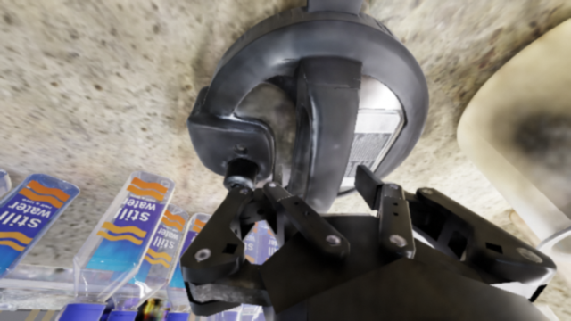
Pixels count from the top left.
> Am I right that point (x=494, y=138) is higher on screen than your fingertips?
Yep.
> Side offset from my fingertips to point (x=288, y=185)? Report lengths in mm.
Lining my fingers up with point (x=288, y=185) takes a sideways move of 25 mm left.
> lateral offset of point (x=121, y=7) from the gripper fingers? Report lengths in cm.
Measured sideways from the fingers, the position of point (x=121, y=7) is 15.2 cm left.
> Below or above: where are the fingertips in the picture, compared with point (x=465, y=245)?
The fingertips appear above point (x=465, y=245) in the picture.
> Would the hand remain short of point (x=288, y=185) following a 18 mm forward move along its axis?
yep
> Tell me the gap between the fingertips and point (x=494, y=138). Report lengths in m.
The gap between the jaw tips and point (x=494, y=138) is about 0.165 m.
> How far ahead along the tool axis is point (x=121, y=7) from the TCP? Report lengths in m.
The forward distance from the fingertips along the gripper's axis to point (x=121, y=7) is 0.019 m.
